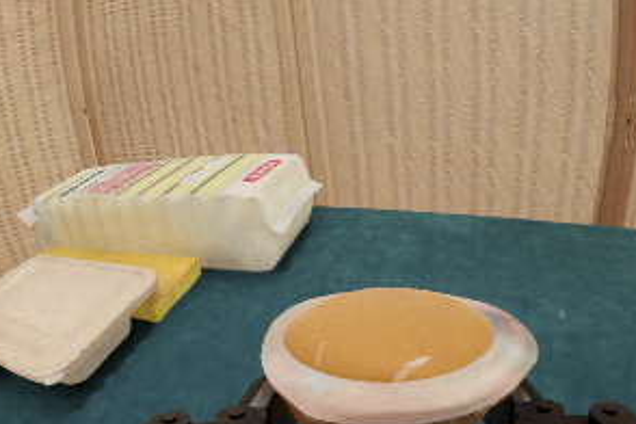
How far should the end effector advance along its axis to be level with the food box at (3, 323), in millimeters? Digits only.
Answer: 69
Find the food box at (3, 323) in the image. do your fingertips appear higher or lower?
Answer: lower
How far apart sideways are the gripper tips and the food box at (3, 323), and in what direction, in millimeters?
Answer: 287 left
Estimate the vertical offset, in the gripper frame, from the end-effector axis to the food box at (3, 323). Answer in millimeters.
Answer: 11 down
